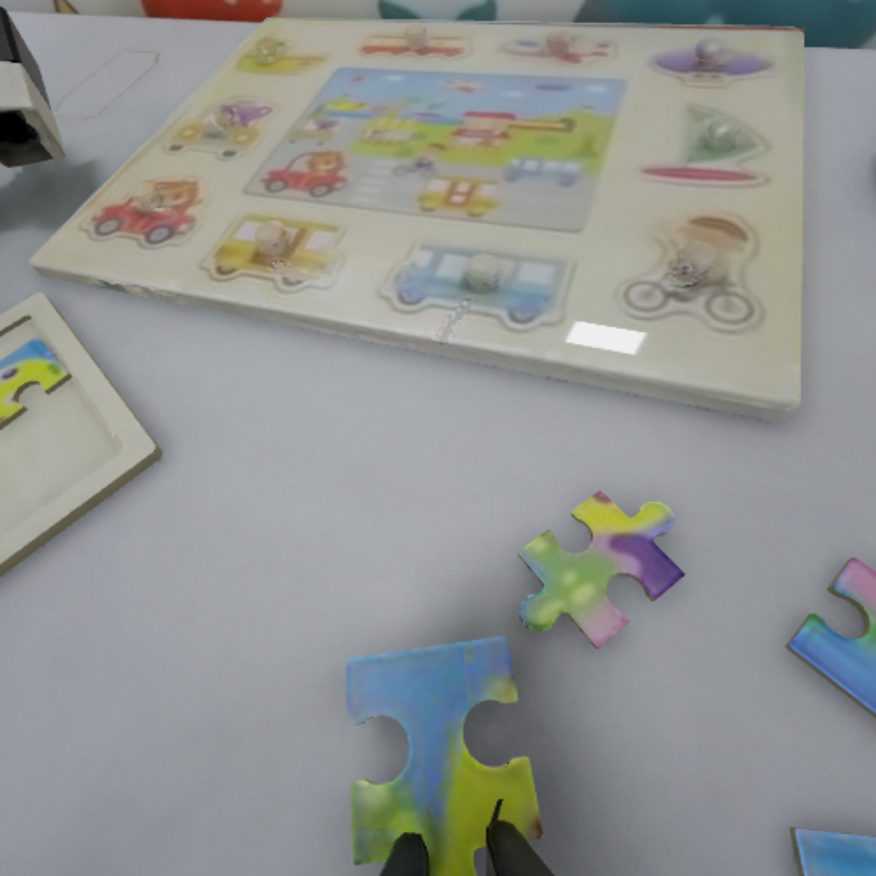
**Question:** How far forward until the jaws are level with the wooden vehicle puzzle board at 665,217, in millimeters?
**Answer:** The wooden vehicle puzzle board at 665,217: 98 mm.

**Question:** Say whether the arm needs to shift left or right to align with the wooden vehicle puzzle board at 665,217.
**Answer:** Right!

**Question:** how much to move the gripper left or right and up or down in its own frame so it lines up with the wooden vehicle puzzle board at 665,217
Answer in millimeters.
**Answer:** Go 75 mm right and 138 mm up.

